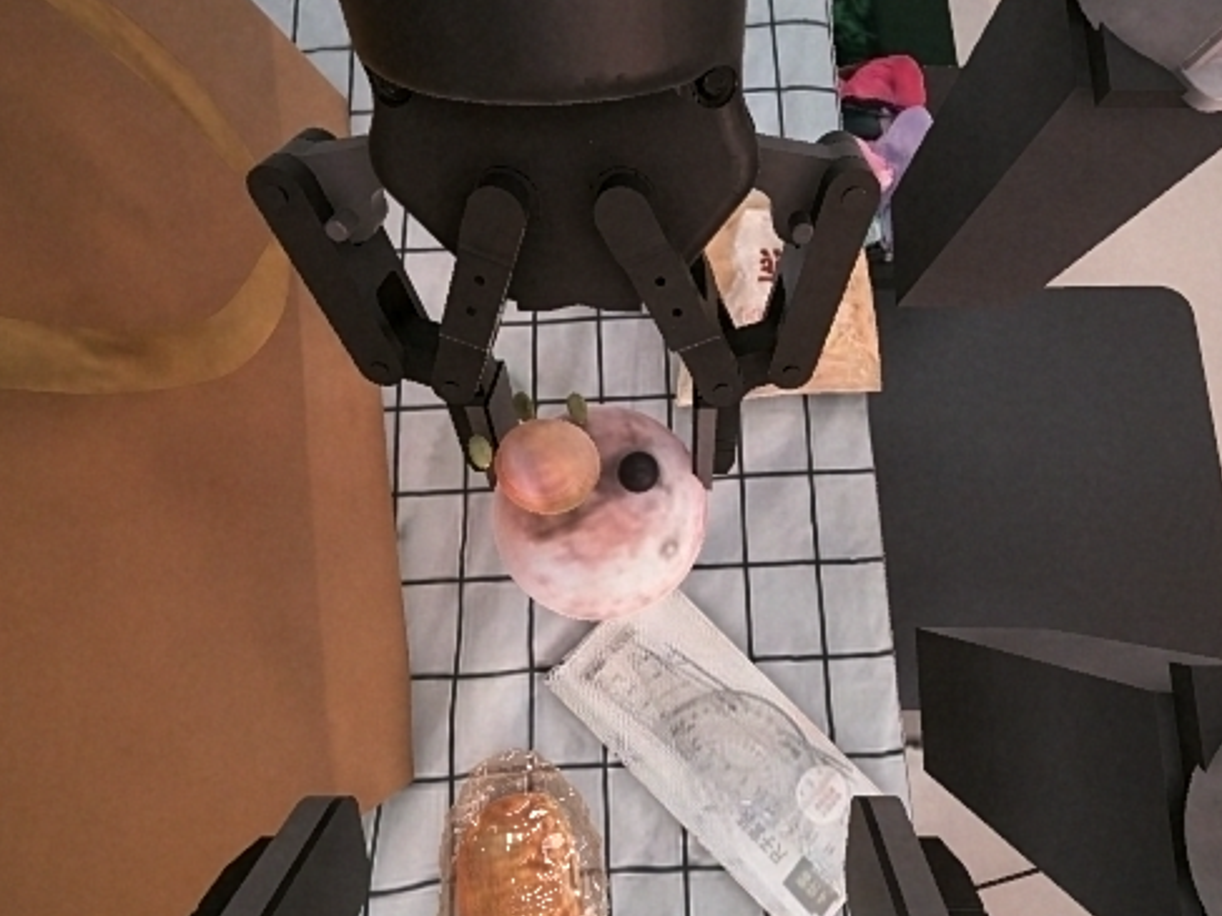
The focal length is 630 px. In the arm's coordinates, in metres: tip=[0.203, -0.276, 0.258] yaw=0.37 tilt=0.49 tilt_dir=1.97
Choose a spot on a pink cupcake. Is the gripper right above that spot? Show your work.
Pink cupcake: pixel (623, 508)
Going straight down, the gripper lands at: (659, 648)
Gap right in the picture ≈ -0.004 m
Gap up in the picture ≈ 0.058 m
Picture right, in the arm's axes = (cos(yaw), sin(yaw)) = (cos(0.37), sin(0.37)) = (0.932, 0.362)
Picture up, in the arm's axes = (-sin(yaw), cos(yaw)) = (-0.362, 0.932)
Move = gap right × picture right + gap up × picture up = -0.004 × (0.932, 0.362) + 0.058 × (-0.362, 0.932) = (-0.025, 0.053) m
Target = tip + move = (0.203, -0.276) + (-0.025, 0.053) = (0.178, -0.223) m
Length of the move = √((-0.025)² + 0.053²) = 0.059 m
Lined up (within 0.02 m)? 0.059 ≥ 0.02, so no
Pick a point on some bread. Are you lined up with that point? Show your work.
Bread: pixel (505, 829)
Going straight down, the gripper lands at: (659, 648)
Gap right in the picture ≈ -0.064 m
Gap up in the picture ≈ -0.072 m
Picture right, in the arm's axes = (cos(yaw), sin(yaw)) = (cos(0.37), sin(0.37)) = (0.932, 0.362)
Picture up, in the arm's axes = (-sin(yaw), cos(yaw)) = (-0.362, 0.932)
Move = gap right × picture right + gap up × picture up = -0.064 × (0.932, 0.362) + (-0.072) × (-0.362, 0.932) = (-0.034, -0.090) m
Target = tip + move = (0.203, -0.276) + (-0.034, -0.090) = (0.169, -0.366) m
Length of the move = √((-0.034)² + (-0.090)²) = 0.096 m
Lined up (within 0.02 m)? 0.096 ≥ 0.02, so no
